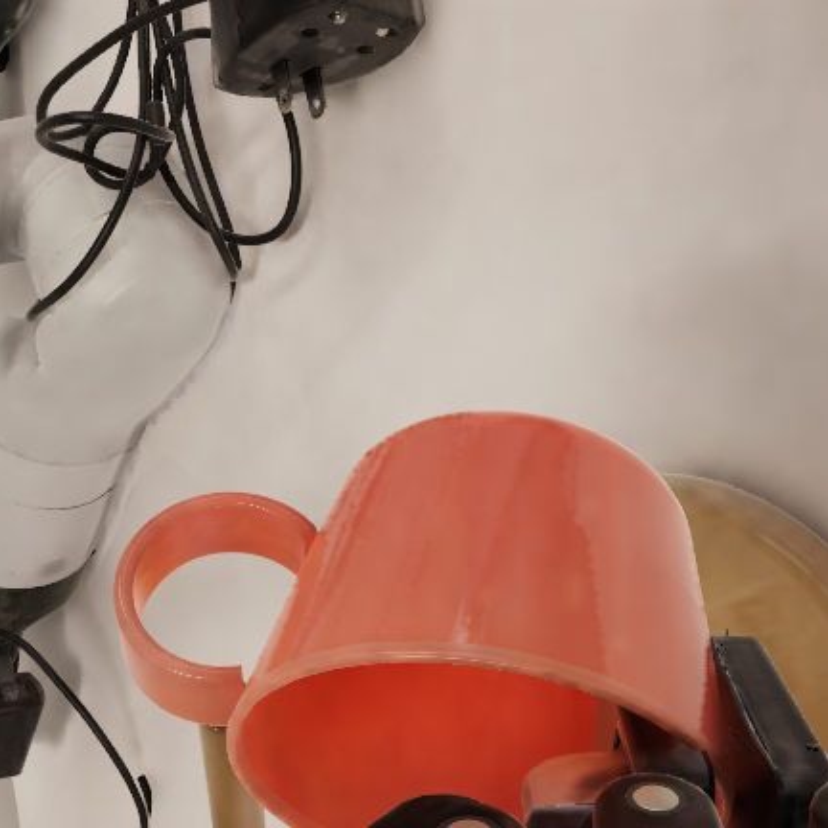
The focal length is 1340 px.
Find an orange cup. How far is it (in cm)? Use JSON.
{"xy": [487, 654], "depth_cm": 13.2}
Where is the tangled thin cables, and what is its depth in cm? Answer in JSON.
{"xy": [89, 117], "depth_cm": 40.3}
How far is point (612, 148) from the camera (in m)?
0.351
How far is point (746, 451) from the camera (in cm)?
31.8
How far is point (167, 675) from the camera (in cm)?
15.4
